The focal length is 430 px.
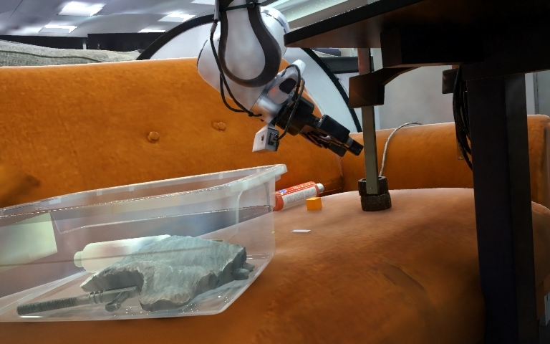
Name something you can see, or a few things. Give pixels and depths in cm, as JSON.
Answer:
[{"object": "clear plastic bin", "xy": [96, 258], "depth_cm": 45.3}, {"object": "black curved cable", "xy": [454, 90], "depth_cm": 68.9}, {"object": "black toy wheel", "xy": [373, 206], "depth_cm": 85.1}]

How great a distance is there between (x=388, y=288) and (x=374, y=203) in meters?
0.315

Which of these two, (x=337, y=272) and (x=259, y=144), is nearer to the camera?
(x=337, y=272)

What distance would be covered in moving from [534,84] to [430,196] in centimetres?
46.3

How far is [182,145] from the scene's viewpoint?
38.27 inches

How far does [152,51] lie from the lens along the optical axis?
123.1 centimetres

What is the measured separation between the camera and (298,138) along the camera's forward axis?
3.847 ft

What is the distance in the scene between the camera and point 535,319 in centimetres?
64.9

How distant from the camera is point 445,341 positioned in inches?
22.10

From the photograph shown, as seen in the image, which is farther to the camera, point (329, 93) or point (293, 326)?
point (329, 93)

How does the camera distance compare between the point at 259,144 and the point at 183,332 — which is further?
the point at 259,144

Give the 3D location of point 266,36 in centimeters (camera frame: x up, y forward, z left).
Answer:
(20.4, 64.3, 1.4)

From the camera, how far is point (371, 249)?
642mm

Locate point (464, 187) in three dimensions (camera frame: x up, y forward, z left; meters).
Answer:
(-0.037, 1.009, -0.449)

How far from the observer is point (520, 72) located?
1.756 ft

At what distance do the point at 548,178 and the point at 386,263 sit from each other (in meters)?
0.580

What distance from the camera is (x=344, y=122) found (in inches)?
67.75

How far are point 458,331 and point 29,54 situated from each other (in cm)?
119.1
